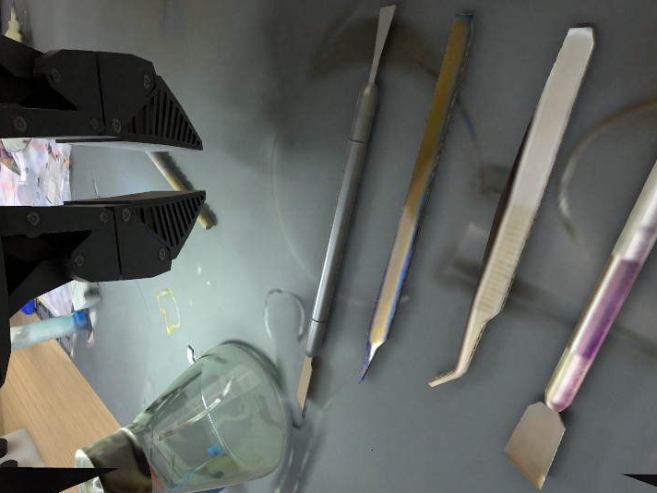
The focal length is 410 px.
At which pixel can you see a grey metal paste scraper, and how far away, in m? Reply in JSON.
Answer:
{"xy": [362, 123], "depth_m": 0.162}

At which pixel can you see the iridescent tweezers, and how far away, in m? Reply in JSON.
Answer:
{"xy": [406, 228], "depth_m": 0.161}

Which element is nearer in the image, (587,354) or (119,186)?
(587,354)

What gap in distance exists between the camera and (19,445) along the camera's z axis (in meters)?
0.633

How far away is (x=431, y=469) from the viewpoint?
0.569ft

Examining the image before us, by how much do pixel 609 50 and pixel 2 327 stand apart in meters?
0.157

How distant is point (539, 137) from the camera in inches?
5.02

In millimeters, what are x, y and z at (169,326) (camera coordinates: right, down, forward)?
(-116, 58, 300)

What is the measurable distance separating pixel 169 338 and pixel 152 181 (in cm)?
11.4

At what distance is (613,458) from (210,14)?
0.851 ft

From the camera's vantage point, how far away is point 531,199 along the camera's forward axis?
131 mm

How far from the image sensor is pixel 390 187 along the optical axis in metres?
0.167

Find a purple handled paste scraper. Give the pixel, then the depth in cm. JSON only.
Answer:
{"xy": [540, 453], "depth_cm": 13.8}

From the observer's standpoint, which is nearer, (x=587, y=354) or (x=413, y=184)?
(x=587, y=354)

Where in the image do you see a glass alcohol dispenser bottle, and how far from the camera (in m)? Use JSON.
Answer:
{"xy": [174, 439], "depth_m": 0.198}

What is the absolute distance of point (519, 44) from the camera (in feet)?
0.428

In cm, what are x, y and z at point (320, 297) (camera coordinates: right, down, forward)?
(-0.4, 2.3, 18.8)

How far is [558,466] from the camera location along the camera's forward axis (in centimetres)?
14.1

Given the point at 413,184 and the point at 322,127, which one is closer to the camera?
the point at 413,184

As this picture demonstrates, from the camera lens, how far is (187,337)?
28.6 cm

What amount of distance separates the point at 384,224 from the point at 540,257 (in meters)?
0.059

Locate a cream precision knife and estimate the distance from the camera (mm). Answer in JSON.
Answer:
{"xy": [166, 169], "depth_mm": 260}
